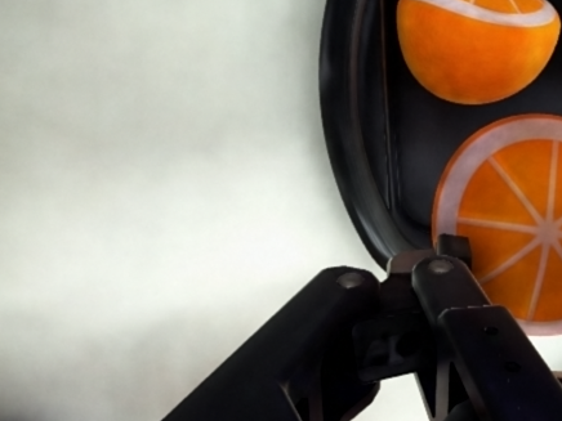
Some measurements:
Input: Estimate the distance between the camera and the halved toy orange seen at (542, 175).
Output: 13.1 cm.
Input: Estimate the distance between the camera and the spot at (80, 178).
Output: 26.4 cm.
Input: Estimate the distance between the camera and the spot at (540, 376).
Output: 8.2 cm.
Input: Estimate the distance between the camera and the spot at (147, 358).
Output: 27.4 cm.
